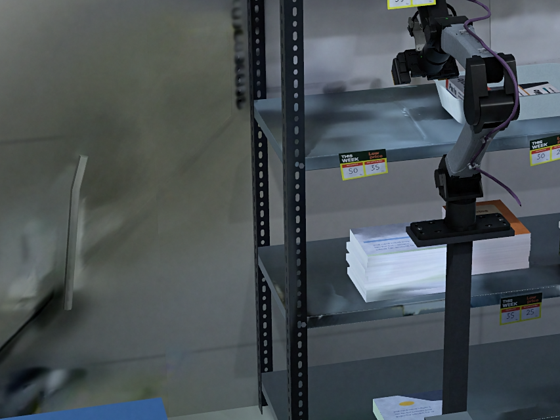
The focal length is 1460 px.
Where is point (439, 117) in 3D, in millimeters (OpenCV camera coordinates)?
(356, -208, 3265)

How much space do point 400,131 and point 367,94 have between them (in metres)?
0.248

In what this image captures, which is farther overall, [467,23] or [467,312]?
[467,312]

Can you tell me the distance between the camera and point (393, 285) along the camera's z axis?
3.272 meters

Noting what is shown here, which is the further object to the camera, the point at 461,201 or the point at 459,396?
the point at 459,396

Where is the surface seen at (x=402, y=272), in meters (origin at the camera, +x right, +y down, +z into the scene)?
(0.274, 0.139, 3.266)

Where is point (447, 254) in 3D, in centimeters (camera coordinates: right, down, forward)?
(35.1, 9.4, 306.5)

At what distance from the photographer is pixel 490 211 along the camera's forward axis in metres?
3.490

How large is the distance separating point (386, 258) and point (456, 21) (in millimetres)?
589

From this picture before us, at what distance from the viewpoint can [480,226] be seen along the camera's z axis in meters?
3.016

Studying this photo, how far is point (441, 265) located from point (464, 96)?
603mm

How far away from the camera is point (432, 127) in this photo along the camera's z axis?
3206mm

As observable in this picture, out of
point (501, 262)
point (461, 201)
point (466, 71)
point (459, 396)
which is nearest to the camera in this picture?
point (466, 71)

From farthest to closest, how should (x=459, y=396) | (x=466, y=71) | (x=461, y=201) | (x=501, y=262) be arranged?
1. (x=501, y=262)
2. (x=459, y=396)
3. (x=461, y=201)
4. (x=466, y=71)

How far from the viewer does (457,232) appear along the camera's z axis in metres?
2.991

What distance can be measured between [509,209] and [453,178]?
0.594 meters

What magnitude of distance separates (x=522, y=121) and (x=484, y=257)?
34.4cm

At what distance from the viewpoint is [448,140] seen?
123.33 inches

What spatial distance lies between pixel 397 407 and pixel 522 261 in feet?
1.489

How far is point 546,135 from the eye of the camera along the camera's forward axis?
3.167 meters

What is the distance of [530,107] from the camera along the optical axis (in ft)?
10.575

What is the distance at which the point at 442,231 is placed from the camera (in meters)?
2.996

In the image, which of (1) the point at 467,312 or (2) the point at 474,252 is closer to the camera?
(1) the point at 467,312
